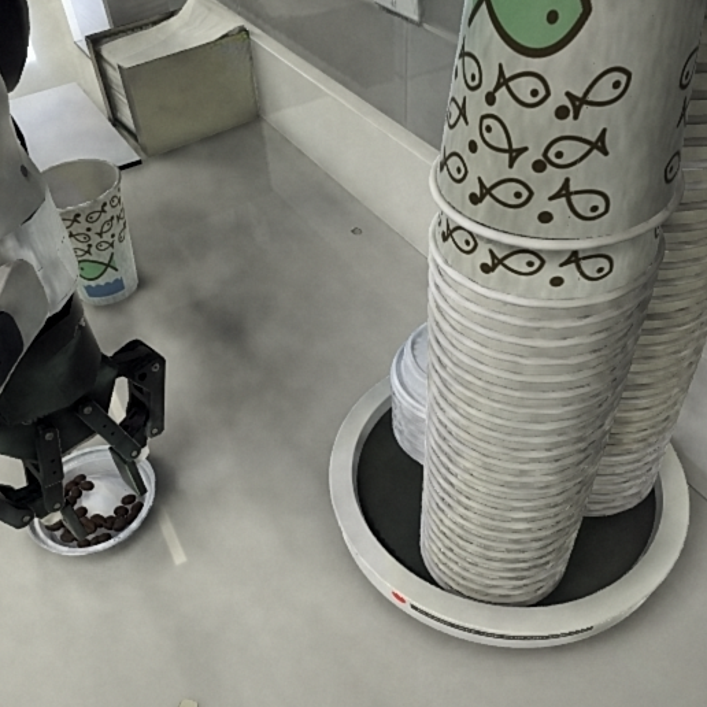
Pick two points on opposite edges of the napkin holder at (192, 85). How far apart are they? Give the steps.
Real span ≈ 21.1 cm
Edge pixels: (102, 100), (252, 56)
Span in the image = √((252 − 102)² + (100 − 56)²) = 156 px
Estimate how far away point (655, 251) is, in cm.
26.2
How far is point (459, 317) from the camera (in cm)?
27.9
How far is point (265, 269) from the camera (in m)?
0.711
